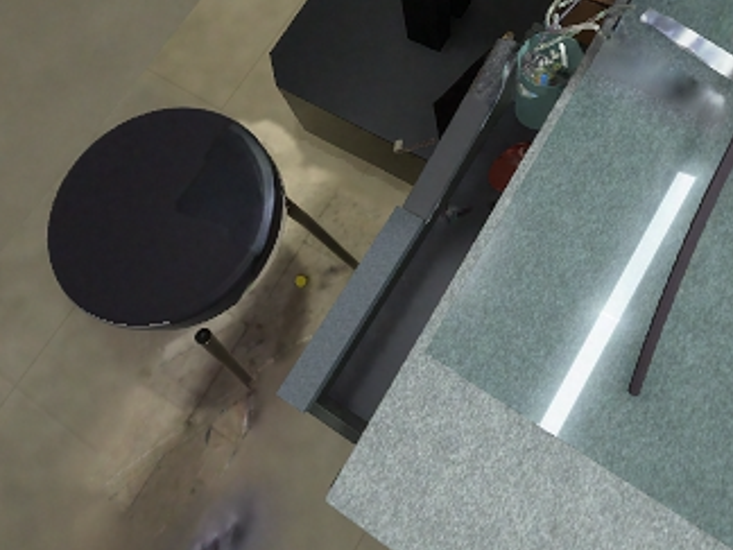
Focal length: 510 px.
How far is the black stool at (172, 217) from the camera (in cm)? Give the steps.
True size ≈ 37.5 cm
Opposite edges: (50, 261), (282, 179)
Apparent size = √((282 − 50)² + (261 − 179)²) = 246 px
Distance = focal length × true size ÷ apparent size = 510 × 37.5 ÷ 246 = 77.7 cm
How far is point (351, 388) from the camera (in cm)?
58.5
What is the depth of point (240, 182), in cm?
78.8
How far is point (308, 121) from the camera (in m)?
1.228
